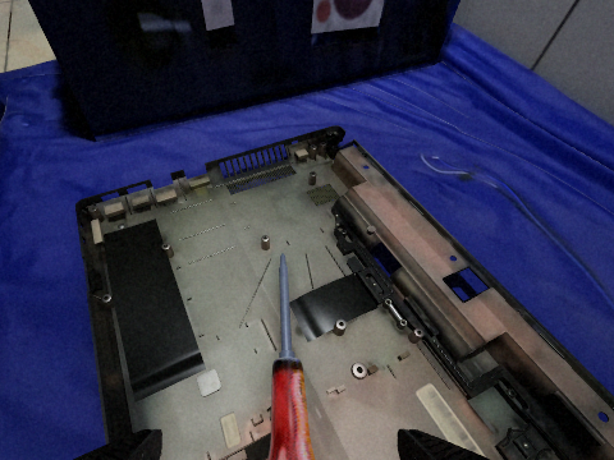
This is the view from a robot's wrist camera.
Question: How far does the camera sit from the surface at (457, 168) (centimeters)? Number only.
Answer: 32.6

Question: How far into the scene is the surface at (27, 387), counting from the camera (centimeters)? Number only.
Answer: 17.2

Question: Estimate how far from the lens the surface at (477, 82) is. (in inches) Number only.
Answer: 16.5

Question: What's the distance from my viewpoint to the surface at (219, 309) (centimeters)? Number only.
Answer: 20.8

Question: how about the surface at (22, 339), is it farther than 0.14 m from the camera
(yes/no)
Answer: Yes.

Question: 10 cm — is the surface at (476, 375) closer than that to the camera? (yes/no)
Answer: No.

